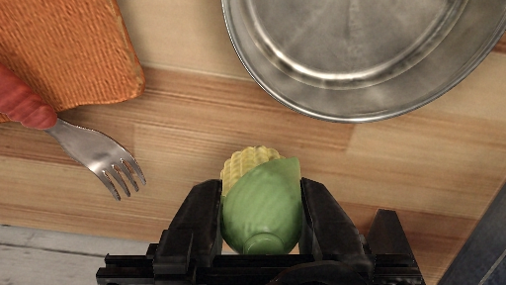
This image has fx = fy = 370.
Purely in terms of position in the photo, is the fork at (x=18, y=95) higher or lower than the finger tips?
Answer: Higher
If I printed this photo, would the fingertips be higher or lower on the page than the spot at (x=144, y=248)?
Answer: Higher
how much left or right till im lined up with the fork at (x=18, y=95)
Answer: Left by 10 centimetres
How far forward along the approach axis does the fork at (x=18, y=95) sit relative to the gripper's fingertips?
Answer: Roughly 1 centimetre
